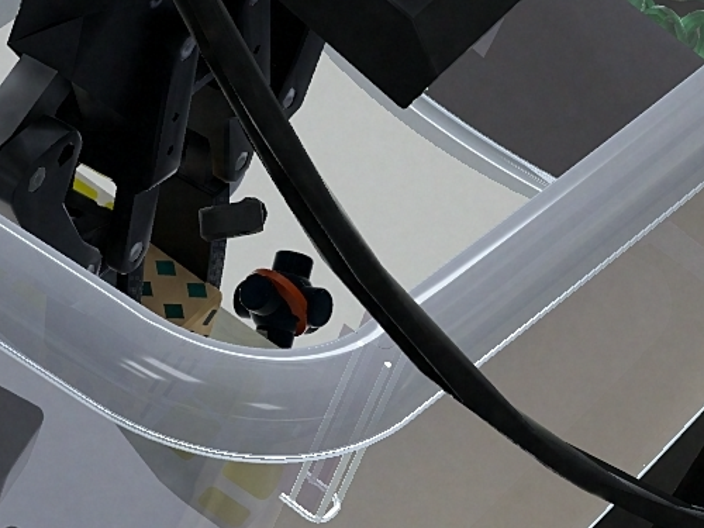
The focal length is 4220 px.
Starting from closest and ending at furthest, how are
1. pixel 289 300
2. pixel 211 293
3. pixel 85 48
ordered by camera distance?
pixel 85 48 < pixel 211 293 < pixel 289 300

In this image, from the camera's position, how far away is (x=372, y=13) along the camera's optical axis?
795mm

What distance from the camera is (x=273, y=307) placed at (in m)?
1.12

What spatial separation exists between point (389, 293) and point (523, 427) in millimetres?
43

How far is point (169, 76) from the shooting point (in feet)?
2.94

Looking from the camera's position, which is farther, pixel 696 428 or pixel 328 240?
pixel 696 428

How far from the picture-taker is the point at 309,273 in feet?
3.70

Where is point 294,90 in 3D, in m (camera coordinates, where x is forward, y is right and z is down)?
(0.967, -0.013, -0.040)

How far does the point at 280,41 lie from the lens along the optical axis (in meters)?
0.97

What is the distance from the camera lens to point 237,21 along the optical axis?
3.002ft

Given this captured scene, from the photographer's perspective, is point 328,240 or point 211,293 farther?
point 211,293

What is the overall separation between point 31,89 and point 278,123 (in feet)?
0.61

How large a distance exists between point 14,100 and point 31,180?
0.060 ft

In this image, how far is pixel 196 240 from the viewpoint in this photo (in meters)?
0.97

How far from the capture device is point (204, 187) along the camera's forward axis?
0.96 meters

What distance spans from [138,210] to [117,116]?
2.8 cm

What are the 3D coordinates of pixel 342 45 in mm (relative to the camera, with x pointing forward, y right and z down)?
(805, -2, -42)
